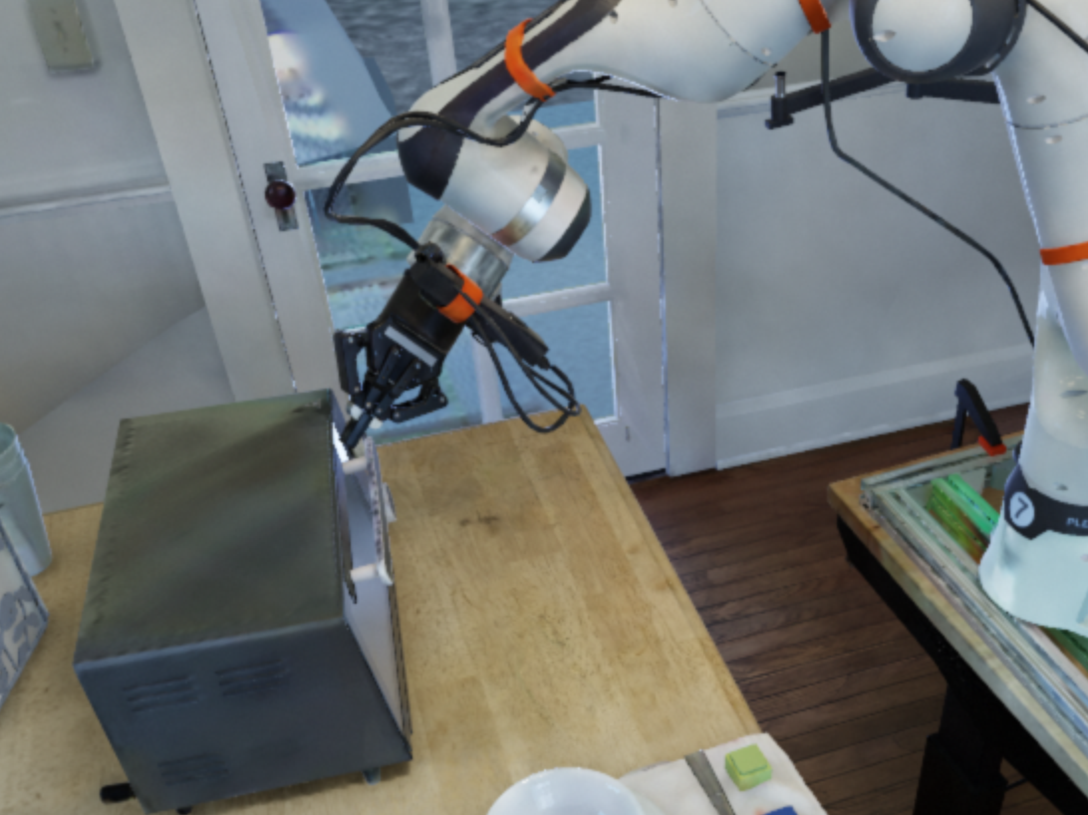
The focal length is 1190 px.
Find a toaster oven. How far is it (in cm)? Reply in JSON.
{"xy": [218, 509], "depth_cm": 105.3}
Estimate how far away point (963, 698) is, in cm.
132.3
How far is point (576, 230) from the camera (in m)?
1.079
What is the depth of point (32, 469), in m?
2.411
